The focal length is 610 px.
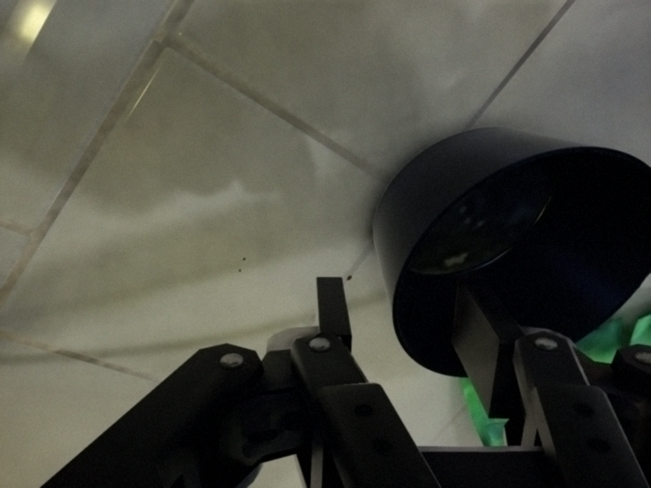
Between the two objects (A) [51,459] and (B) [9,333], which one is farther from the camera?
(A) [51,459]

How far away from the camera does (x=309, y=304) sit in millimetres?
237

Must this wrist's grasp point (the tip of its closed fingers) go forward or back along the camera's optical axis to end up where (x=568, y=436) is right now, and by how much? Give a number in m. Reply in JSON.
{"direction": "back", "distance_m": 0.081}

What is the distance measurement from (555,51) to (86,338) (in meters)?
0.192

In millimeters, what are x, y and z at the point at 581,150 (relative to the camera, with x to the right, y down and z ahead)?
(74, -27, 176)

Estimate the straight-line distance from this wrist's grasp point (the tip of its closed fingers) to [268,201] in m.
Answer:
0.061

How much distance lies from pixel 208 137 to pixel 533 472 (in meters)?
0.134

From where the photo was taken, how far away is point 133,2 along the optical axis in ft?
0.531

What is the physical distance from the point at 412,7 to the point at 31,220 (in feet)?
0.436

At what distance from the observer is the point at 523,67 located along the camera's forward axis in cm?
21.1

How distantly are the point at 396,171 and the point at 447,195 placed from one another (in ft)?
0.144

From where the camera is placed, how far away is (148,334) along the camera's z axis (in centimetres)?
22.0

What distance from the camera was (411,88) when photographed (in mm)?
201

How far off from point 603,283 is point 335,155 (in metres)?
0.112

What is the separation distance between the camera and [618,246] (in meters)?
0.225

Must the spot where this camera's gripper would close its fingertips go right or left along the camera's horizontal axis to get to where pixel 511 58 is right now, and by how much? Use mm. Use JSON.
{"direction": "right", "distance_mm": 43}

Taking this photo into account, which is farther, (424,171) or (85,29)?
(424,171)

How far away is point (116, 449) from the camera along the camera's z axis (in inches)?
3.68

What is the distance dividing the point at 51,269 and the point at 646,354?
0.169 m

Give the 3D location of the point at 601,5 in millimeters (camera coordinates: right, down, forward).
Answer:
(94, -82, 208)

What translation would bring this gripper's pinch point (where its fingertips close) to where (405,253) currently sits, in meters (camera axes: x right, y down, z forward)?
(0.003, -0.015, 0.005)

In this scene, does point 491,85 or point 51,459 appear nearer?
point 491,85

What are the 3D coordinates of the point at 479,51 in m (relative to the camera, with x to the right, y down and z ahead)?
(0.051, -0.064, 0.202)

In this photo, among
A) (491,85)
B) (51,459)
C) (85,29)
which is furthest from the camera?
(51,459)

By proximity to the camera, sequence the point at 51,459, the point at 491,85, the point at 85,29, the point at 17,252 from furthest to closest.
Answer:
the point at 51,459 → the point at 491,85 → the point at 17,252 → the point at 85,29

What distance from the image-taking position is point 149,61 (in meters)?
0.171

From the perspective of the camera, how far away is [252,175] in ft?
0.656
